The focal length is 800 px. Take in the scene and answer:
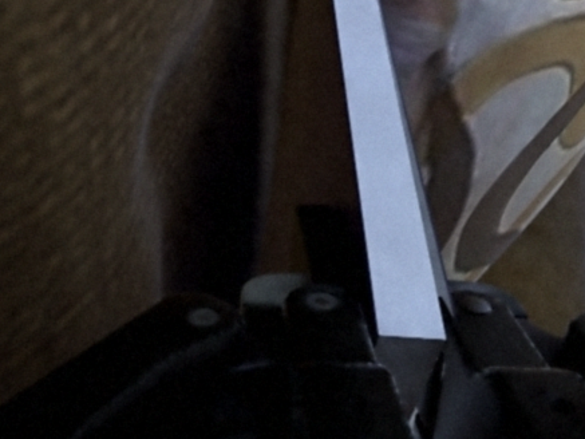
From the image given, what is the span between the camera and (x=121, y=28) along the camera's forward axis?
117 mm

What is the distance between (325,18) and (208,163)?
0.053 metres

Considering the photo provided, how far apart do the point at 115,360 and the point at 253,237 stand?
22.0 cm

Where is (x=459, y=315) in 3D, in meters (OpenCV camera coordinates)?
(0.025, 0.014, 0.126)

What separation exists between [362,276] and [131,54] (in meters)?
0.051

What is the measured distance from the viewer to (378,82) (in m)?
0.162

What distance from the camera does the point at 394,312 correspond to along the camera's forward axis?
12.4 centimetres

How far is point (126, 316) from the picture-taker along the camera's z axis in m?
0.150

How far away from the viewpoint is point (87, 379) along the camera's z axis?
10.1 centimetres

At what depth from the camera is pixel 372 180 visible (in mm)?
142

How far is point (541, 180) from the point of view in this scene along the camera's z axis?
0.384m

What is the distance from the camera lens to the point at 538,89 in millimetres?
314

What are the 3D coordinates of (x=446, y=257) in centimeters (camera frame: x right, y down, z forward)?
(6.9, 1.7, 38.0)
